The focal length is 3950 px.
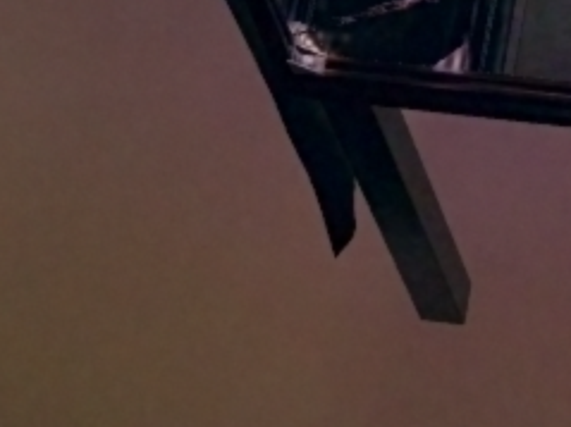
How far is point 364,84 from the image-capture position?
354.8 centimetres

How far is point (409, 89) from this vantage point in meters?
3.539

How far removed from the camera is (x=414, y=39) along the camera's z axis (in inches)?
140.19

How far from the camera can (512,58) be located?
3539 millimetres

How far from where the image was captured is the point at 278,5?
11.284 ft

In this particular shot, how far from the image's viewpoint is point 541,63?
3.532 metres

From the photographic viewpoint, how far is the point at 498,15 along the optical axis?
11.663 feet

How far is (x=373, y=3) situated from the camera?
140.90 inches

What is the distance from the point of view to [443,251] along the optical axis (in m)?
4.079
